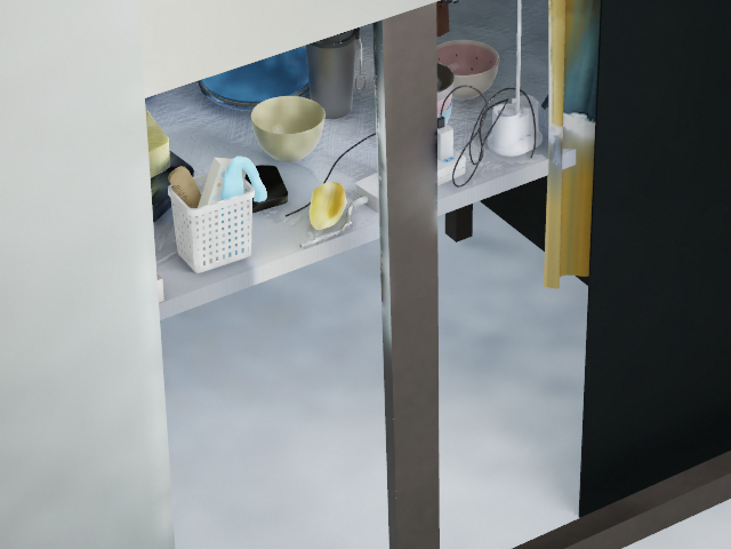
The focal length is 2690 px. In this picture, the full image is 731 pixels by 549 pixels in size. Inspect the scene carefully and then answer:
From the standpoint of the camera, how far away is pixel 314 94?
4.383 metres

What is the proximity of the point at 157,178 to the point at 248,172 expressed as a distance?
0.257m

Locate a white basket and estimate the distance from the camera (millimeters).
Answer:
(200, 257), 4022 millimeters

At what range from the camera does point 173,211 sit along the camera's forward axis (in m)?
4.033

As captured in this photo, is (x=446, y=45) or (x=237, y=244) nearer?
(x=237, y=244)

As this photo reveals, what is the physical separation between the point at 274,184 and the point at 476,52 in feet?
1.599

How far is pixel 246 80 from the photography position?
4.474m

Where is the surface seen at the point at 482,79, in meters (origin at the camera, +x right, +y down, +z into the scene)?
(0.192, -0.319, 4.405)

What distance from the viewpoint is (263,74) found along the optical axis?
448.6 centimetres

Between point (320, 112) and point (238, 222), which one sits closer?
point (238, 222)

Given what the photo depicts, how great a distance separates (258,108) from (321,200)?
275 mm

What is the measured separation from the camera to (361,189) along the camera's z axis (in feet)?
13.719

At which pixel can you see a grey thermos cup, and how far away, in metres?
(329, 72), 4.342 metres

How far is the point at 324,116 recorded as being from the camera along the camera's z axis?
14.040 ft

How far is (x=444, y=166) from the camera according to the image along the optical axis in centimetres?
422.8

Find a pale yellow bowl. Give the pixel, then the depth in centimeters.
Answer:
(286, 118), 434.3 centimeters

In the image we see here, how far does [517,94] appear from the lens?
426.9 centimetres

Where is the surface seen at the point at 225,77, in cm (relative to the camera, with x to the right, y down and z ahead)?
(-23.4, -32.9, 448.5)

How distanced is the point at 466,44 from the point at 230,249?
67.6 centimetres
